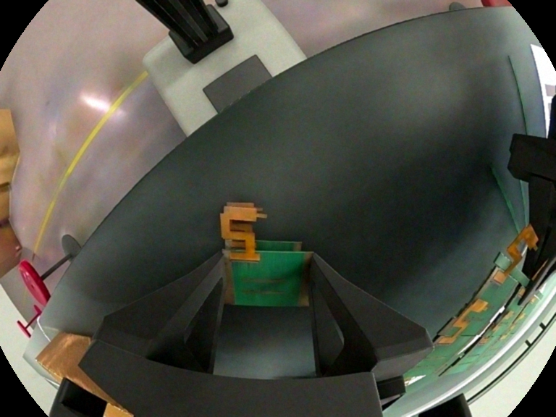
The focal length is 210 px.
From the lens, the small green board at (245,269) is about 0.107 metres away.
Measured from the camera, the stool at (67,242) is 0.953 metres away.
For the spot at pixel (240,111) versus the spot at pixel (408,406), the deeper object is the spot at pixel (408,406).
In the real scene, the small green board at (245,269) and the stool at (67,242) are separated by 1.679 metres, point to point.
In camera coordinates, the spot at pixel (460,347) has a depth of 0.072 metres.
